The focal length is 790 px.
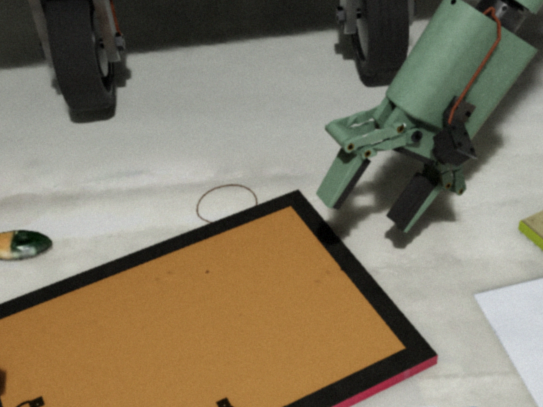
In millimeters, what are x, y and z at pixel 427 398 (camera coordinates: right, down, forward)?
(125, 156, 626)

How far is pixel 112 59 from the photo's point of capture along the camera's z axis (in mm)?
910

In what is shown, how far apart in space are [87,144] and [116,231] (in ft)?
0.54

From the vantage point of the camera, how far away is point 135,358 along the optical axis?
0.66 m

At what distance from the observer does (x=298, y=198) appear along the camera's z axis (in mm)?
800

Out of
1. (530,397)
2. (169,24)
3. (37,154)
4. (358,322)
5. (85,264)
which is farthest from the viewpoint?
(169,24)

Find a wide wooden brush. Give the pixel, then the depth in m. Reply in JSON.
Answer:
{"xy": [20, 242], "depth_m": 0.779}

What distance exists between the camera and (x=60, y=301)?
0.72 metres

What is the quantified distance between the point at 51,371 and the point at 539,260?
17.65 inches

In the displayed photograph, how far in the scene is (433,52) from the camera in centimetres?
59.5

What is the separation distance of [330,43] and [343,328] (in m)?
0.50

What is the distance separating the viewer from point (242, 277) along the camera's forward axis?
72.5cm

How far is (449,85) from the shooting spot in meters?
0.61

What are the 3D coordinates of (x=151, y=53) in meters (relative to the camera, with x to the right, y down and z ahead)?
(-0.163, -0.204, 1.071)

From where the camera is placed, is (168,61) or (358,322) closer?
(358,322)

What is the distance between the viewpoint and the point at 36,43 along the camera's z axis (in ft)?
3.66

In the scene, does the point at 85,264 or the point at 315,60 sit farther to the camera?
the point at 315,60
